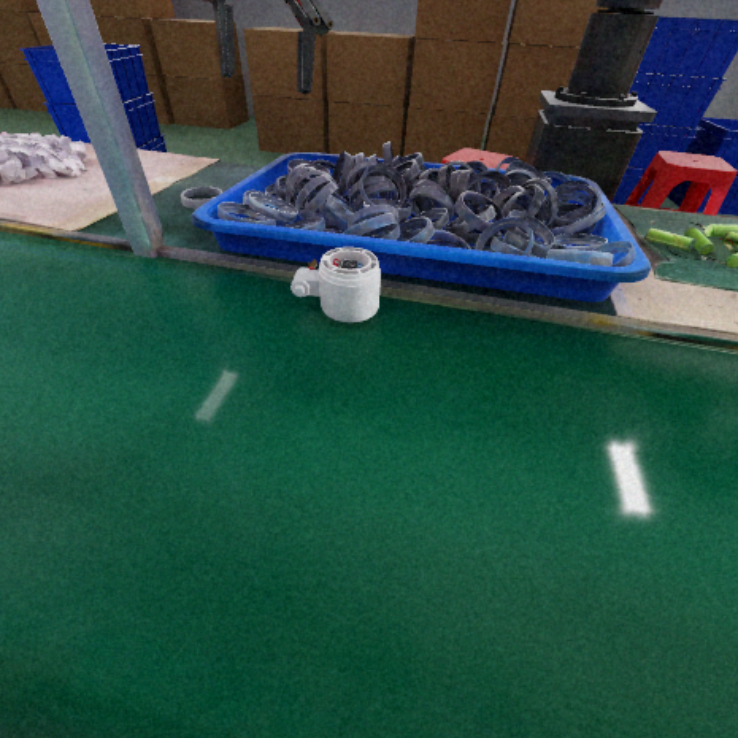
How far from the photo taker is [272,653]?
179 millimetres

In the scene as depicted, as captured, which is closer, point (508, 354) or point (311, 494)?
point (311, 494)

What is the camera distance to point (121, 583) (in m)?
0.198

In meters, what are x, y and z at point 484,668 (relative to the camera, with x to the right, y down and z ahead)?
(0.053, 0.139, 0.179)

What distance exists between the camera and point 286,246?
1.427 ft

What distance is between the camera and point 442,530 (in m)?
0.228

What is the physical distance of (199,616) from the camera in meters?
0.189

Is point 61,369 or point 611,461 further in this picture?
point 61,369

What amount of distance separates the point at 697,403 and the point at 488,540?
22.4cm

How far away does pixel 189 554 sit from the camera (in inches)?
8.30

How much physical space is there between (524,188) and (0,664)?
0.591 m

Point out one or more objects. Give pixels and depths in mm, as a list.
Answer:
- blue tray (446, 264): 407 mm
- grey ring (281, 205): 508 mm
- white round housing (348, 289): 349 mm

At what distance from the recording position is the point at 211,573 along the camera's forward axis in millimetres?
204

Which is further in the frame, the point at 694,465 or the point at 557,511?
the point at 694,465

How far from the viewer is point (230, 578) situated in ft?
0.665

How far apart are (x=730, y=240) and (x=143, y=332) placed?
692 mm

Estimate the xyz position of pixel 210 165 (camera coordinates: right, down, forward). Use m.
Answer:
(-0.278, -0.353, 0.701)

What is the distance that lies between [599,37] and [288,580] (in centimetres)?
88.0
